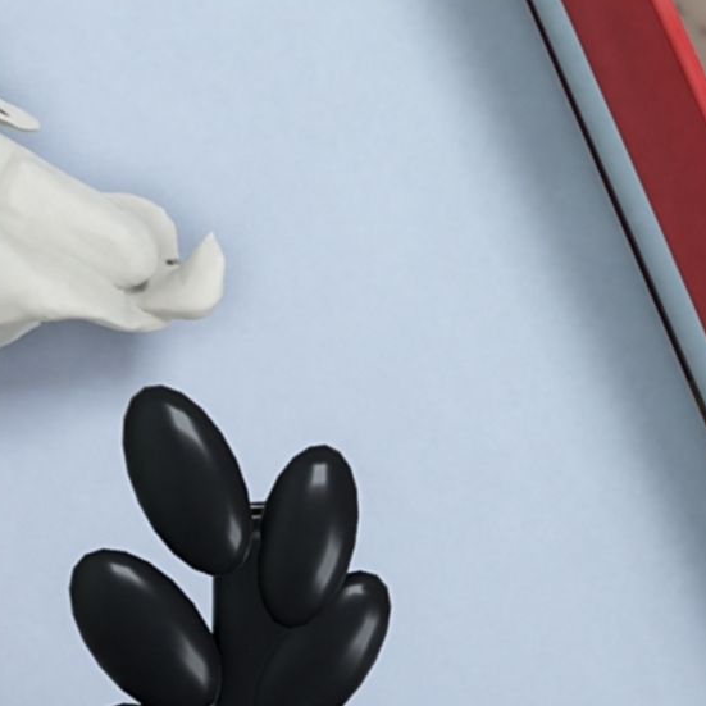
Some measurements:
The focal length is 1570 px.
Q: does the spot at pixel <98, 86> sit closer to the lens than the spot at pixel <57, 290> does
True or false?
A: false
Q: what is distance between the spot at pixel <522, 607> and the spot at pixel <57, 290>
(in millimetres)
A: about 71 millimeters
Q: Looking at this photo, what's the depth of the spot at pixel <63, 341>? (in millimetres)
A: about 175 millimeters
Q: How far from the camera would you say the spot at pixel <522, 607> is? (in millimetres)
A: about 183 millimeters
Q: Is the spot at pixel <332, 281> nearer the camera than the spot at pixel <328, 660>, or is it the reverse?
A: the spot at pixel <328, 660>
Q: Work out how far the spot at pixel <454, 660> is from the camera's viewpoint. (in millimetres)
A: about 183 millimeters
